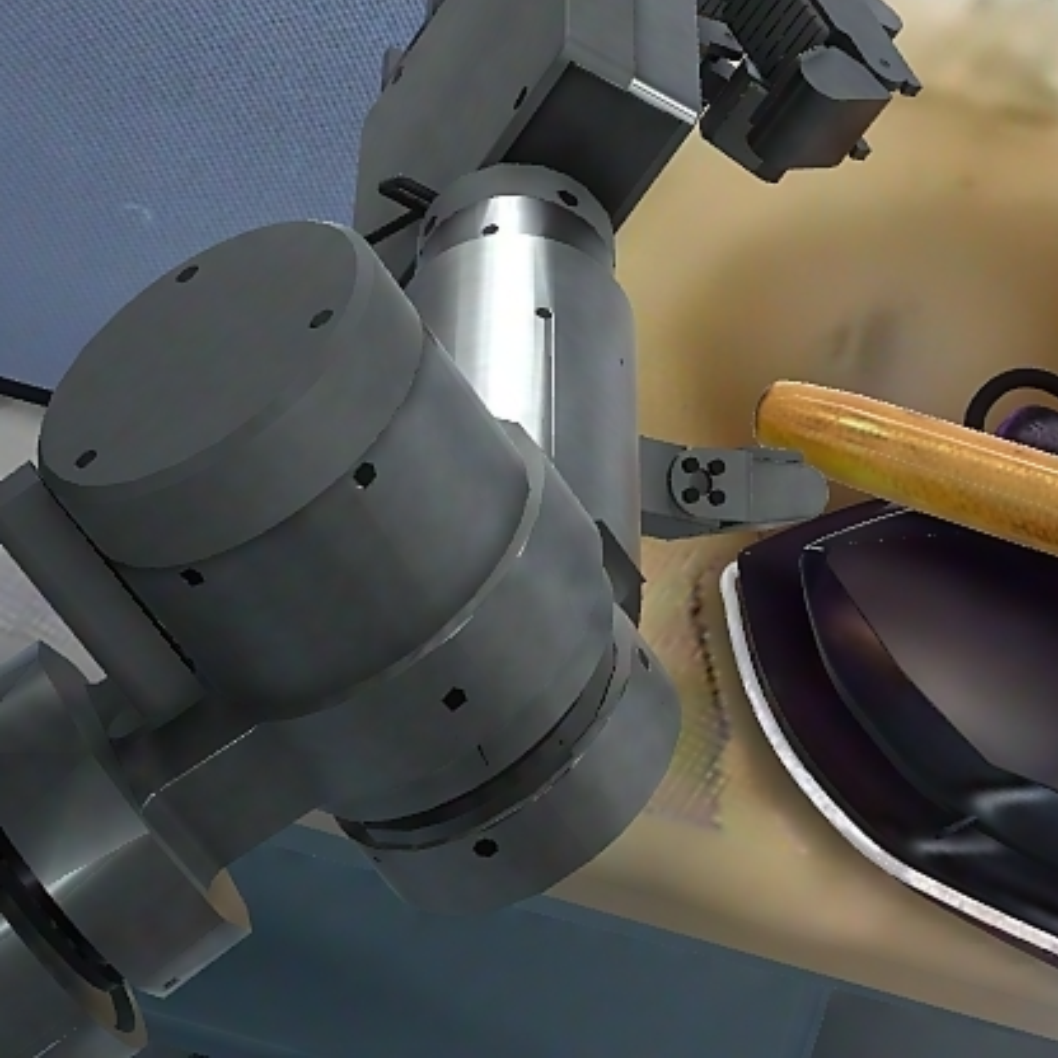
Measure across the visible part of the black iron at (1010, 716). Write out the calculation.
Physical size ≈ 16.2 cm
Edges: (1010, 369), (1010, 945)
Size in the image = 945 − 369 = 576 px
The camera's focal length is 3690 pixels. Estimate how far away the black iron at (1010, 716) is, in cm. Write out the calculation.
Distance from the camera = focal length × physical size ÷ size in the image = 3690 × 16.2 ÷ 576 = 103.8 cm
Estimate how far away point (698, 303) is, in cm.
116.1
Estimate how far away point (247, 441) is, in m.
0.58
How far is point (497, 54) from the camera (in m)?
0.80
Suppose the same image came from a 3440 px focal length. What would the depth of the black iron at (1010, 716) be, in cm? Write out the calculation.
Distance from the camera = focal length × physical size ÷ size in the image = 3440 × 16.2 ÷ 576 = 96.8 cm
